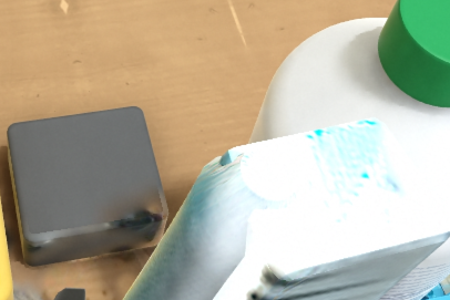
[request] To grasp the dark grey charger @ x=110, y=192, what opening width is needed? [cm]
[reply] 6.8 cm
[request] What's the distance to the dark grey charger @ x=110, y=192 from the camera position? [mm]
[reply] 385 mm
